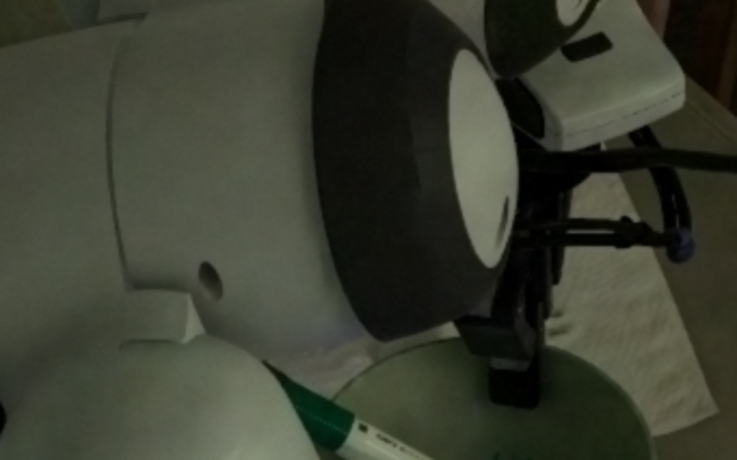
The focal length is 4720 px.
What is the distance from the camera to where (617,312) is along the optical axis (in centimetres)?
230.3

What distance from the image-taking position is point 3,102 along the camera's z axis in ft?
4.76

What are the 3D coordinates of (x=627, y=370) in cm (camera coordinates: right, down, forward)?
(12.5, 6.8, 227.8)

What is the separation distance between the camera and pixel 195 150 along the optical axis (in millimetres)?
1423

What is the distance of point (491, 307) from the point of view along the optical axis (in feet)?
6.49

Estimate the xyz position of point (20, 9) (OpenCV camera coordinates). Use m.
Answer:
(-0.183, -0.116, 2.479)

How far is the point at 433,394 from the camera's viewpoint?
6.819 feet

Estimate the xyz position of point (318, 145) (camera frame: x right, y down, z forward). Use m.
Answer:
(-0.015, -0.025, 1.413)

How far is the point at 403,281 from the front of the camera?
1.42 m

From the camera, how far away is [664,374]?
2275mm

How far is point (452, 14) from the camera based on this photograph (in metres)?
1.81

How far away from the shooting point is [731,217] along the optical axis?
2.34 meters
